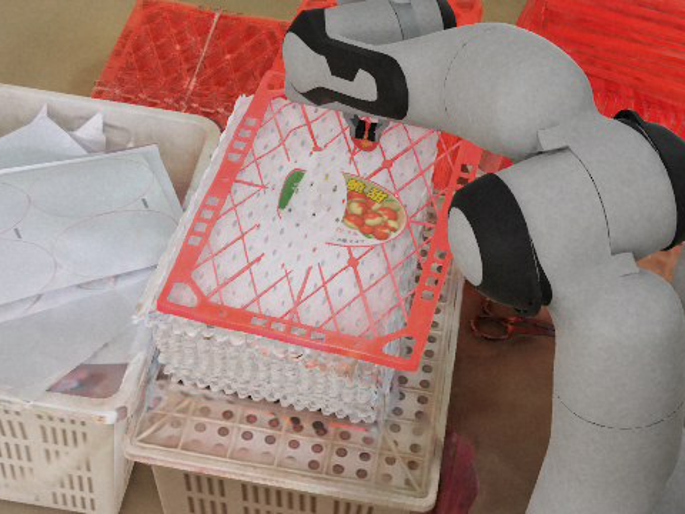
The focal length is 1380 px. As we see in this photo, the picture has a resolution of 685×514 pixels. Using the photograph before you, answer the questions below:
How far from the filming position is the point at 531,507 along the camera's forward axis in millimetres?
1246

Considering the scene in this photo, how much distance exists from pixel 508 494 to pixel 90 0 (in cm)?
123.0

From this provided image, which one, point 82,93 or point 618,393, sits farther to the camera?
point 82,93

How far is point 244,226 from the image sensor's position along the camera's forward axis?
1.59m

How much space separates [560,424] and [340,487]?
0.46 metres

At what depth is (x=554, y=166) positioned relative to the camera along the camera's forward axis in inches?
43.90

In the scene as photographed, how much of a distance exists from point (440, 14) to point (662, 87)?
1.578ft

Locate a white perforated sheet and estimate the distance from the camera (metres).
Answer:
(328,252), 1.564 metres

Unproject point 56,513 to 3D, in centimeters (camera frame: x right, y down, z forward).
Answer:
(-38.1, 34.1, 183.0)

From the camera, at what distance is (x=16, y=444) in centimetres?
170.6

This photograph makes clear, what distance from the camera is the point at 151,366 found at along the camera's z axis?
5.494 ft

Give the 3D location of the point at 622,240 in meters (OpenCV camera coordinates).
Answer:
(0.224, -0.013, 1.113)

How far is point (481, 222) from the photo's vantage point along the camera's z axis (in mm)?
1095

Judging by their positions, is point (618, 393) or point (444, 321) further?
point (444, 321)

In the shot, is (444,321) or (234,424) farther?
(444,321)

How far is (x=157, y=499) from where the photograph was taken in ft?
6.09

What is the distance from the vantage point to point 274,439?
5.310 ft

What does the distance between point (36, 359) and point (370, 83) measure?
0.59 m

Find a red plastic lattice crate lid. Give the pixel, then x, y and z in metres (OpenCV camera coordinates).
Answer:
(473, 152), at (0.159, -0.128, 1.689)
